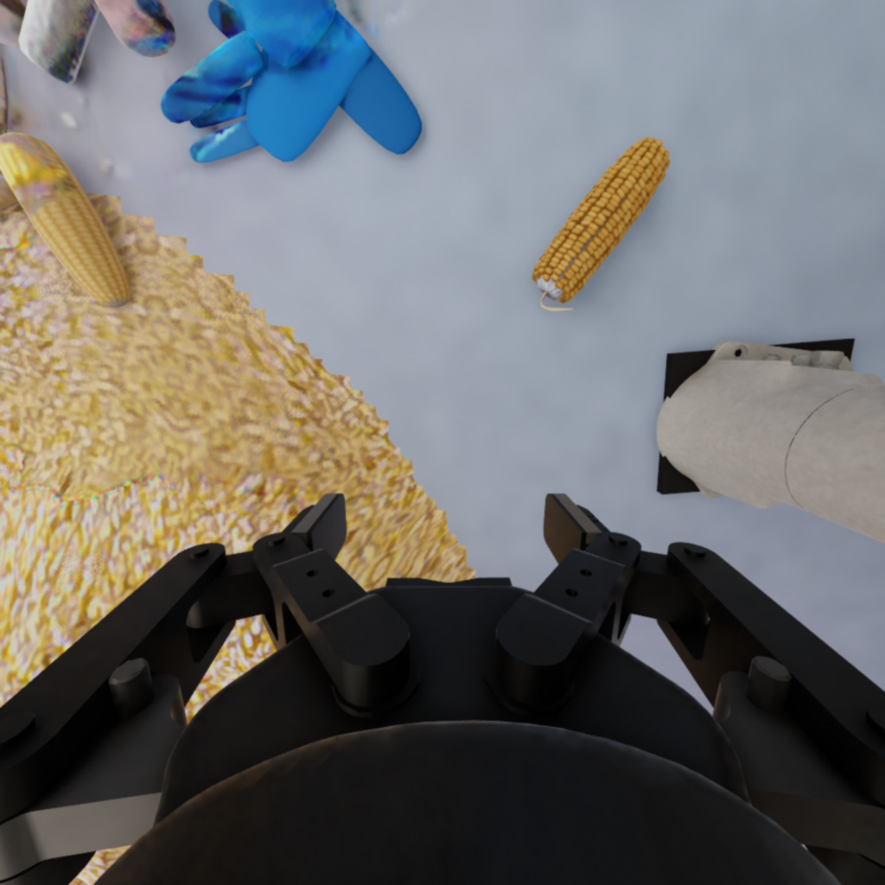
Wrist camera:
| measured fingertip distance to the yellow corn ear at column 571, row 254 | 29.4 centimetres |
| the point at column 178, row 515 lateral side vs the fingertips | left |
| gripper lateral delta to the point at column 363, row 70 | 7.3 centimetres to the left |
